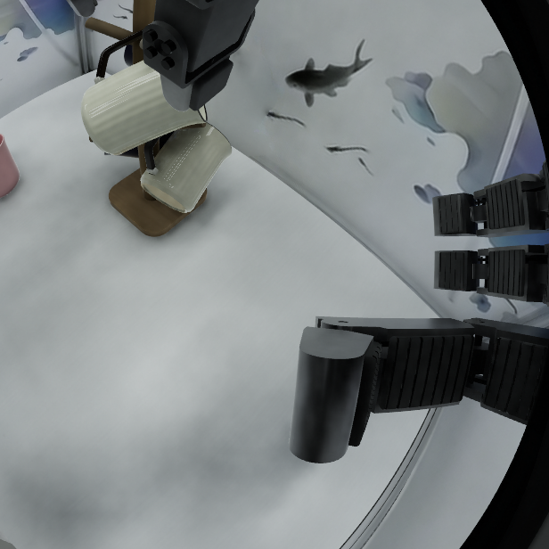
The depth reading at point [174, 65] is 6.0 cm.
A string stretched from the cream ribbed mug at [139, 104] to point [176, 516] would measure 40.7 cm.
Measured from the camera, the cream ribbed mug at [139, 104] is 17.5 cm away.
